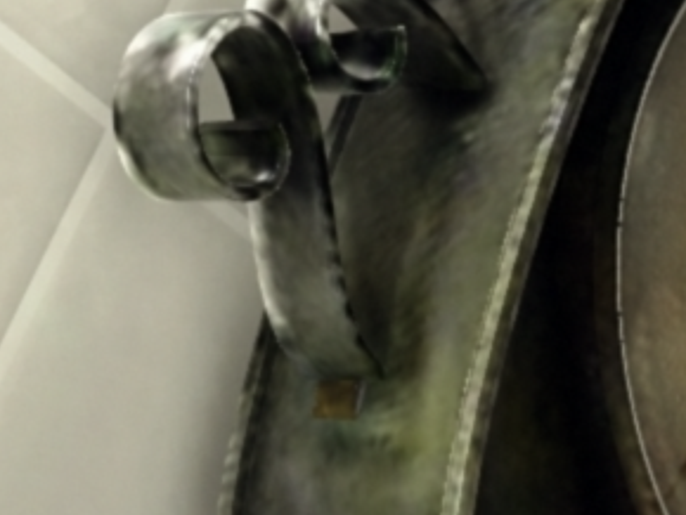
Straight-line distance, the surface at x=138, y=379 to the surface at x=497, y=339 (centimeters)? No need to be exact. 6 cm
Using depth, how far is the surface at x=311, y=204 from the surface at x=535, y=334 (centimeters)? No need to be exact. 4 cm
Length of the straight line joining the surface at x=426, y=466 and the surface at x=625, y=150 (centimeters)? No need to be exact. 6 cm
